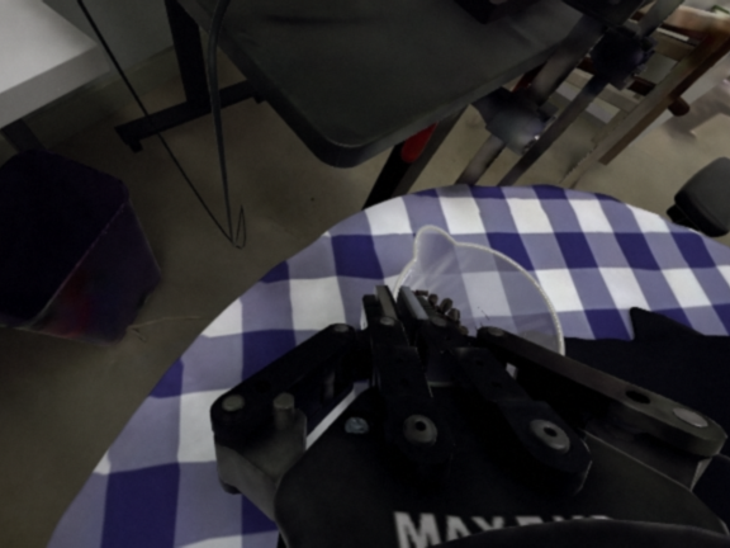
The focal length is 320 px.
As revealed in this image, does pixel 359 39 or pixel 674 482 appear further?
pixel 359 39

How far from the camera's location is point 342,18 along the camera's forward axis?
19.7cm

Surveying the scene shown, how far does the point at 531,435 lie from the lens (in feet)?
0.237

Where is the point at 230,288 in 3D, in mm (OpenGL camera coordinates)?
(-441, -46, -967)

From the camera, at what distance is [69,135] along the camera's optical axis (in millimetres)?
972

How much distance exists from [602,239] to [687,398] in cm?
16.4

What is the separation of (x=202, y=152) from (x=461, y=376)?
1308mm

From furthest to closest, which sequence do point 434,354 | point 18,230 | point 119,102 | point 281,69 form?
point 119,102
point 18,230
point 281,69
point 434,354

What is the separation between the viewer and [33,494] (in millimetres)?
635

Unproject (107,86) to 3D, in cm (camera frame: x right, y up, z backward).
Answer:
(-91.1, 65.5, -99.5)

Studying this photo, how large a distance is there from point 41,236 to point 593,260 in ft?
3.359

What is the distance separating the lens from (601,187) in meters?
1.724

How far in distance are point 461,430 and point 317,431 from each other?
177 millimetres

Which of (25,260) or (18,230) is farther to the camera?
(25,260)

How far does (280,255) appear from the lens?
3.498 feet

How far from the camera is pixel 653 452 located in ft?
0.296

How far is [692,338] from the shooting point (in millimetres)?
338
